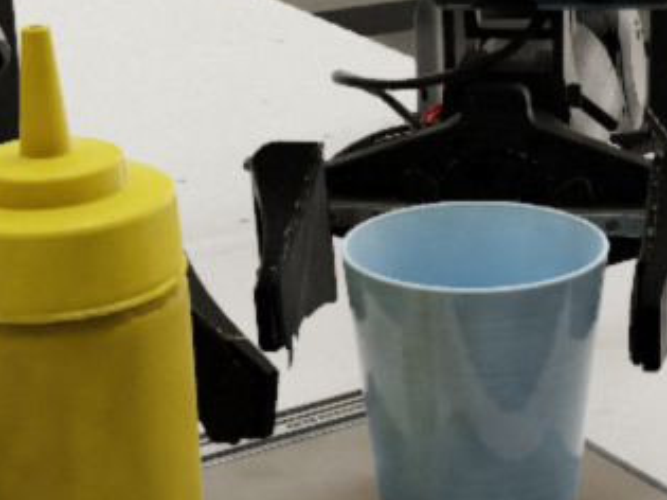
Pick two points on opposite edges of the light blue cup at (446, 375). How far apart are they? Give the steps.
Actual span ≈ 6.4 cm
Edge pixels: (359, 375), (592, 375)
Apparent span = 592 - 359 = 233 px
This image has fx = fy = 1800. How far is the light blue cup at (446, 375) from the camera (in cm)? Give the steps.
Distance from the camera = focal length * actual span / apparent span = 1800 * 6.4 / 233 = 49.4 cm
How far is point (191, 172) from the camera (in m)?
0.996
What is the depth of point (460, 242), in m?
0.542
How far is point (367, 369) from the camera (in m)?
0.503
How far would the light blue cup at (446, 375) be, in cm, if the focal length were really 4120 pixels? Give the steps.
Distance from the camera = focal length * actual span / apparent span = 4120 * 6.4 / 233 = 113.2 cm
